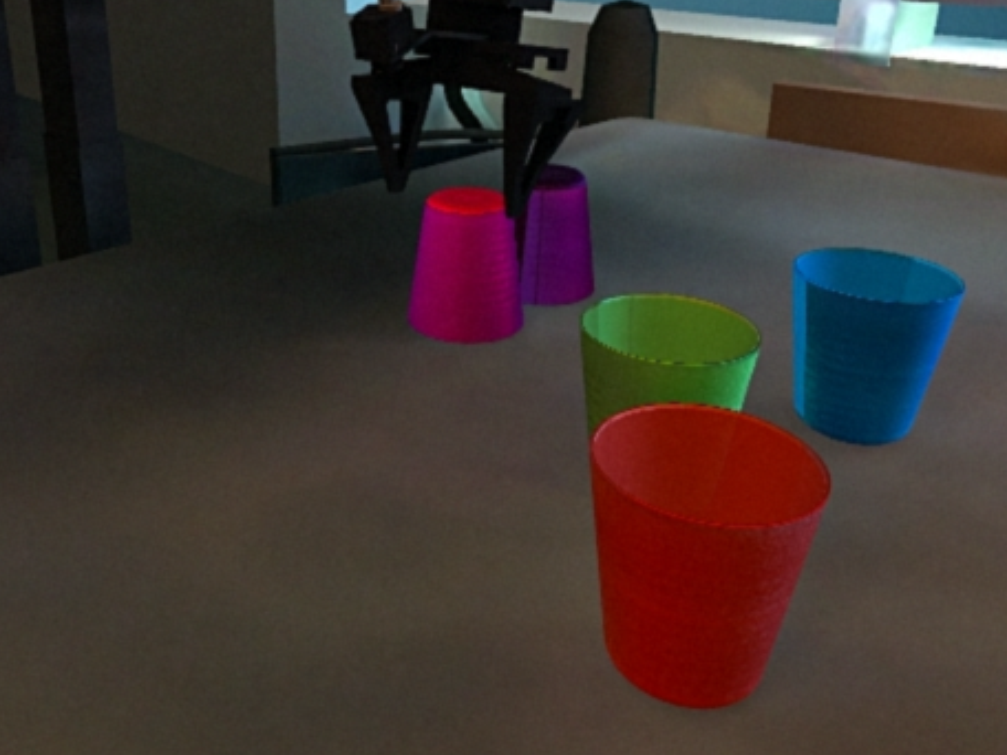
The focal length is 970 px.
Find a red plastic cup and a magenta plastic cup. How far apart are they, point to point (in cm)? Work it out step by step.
Red plastic cup: pixel (709, 555), depth ≈ 29.2 cm
Magenta plastic cup: pixel (460, 272), depth ≈ 59.1 cm
Difference across the image ≈ 9.2 cm
Depth difference = 59.1 − 29.2 = 29.9 cm
Distance = √(difference across the image² + depth difference²) = √(9.2² + 29.9²) = 31.3 cm
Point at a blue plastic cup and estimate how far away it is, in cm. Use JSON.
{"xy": [866, 349], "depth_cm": 45.6}
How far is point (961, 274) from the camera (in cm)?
70.2
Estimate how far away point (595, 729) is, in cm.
32.1
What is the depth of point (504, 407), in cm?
52.5
